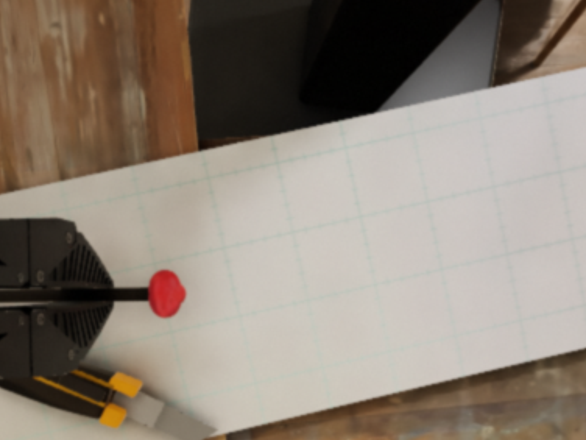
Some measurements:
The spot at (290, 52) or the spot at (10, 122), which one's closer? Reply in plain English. Of the spot at (290, 52) and the spot at (10, 122), the one nearer the lens is the spot at (10, 122).
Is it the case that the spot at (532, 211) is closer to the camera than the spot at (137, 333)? no
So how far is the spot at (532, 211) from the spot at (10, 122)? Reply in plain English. The actual distance between the spot at (532, 211) and the spot at (10, 122) is close to 375mm.
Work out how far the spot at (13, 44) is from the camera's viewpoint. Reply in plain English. Measured from the camera, the spot at (13, 44) is 244mm away.
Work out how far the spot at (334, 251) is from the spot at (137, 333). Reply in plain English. The distance from the spot at (334, 251) to the spot at (137, 333) is 150mm.
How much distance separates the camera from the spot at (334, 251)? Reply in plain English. The photo places the spot at (334, 251) at a depth of 263mm.
